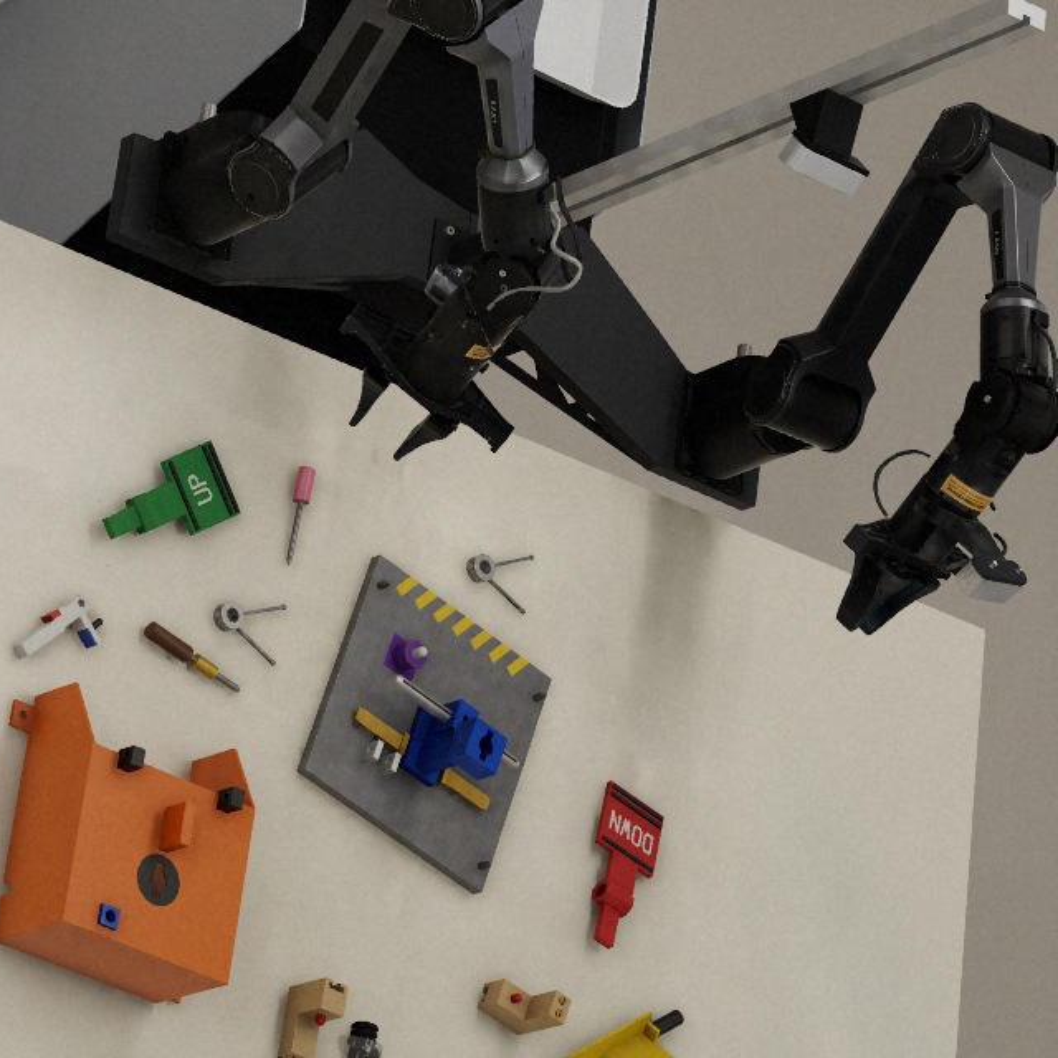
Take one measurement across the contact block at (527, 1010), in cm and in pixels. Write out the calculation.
Physical size: about 7.5 cm
Endpoints: (480, 1000), (565, 1018)
Apparent size = sqrt((565 - 480)^2 + (1018 - 1000)^2) = 87 px
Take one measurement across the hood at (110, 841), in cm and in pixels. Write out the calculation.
Physical size: about 18.9 cm
Endpoints: (11, 826), (246, 863)
Apparent size = sqrt((246 - 11)^2 + (863 - 826)^2) = 238 px
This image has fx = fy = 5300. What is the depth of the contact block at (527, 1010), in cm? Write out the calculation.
Distance = focal length * physical size / apparent size = 5300 * 7.5 / 87 = 456.9 cm
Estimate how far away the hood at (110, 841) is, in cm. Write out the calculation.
Distance = focal length * physical size / apparent size = 5300 * 18.9 / 238 = 420.9 cm
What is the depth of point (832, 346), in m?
4.611
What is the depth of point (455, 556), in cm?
456.1
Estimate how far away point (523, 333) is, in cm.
464.0
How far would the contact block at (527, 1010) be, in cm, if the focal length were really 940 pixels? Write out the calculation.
Distance = focal length * physical size / apparent size = 940 * 7.5 / 87 = 81.0 cm
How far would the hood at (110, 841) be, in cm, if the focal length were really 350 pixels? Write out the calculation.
Distance = focal length * physical size / apparent size = 350 * 18.9 / 238 = 27.8 cm
